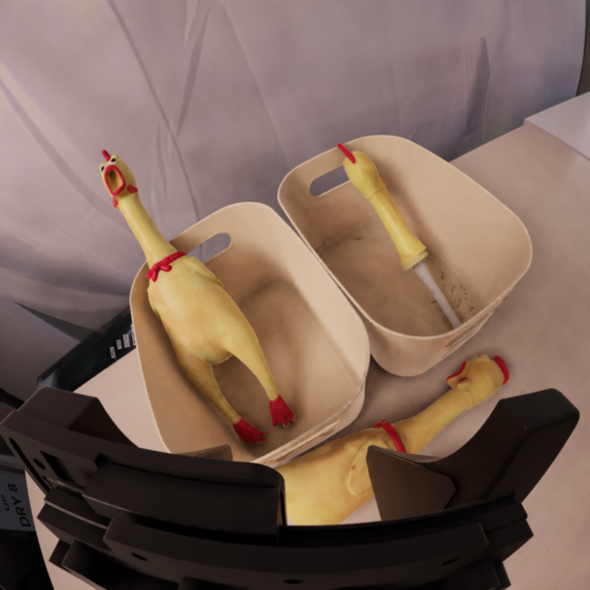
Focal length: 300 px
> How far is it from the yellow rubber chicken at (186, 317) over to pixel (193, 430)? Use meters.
about 0.108 meters
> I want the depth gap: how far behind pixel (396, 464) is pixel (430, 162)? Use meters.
about 0.189 meters
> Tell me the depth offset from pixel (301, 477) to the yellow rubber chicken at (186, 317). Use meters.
about 0.065 meters
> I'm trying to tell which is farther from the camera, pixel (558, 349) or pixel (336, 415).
pixel (558, 349)
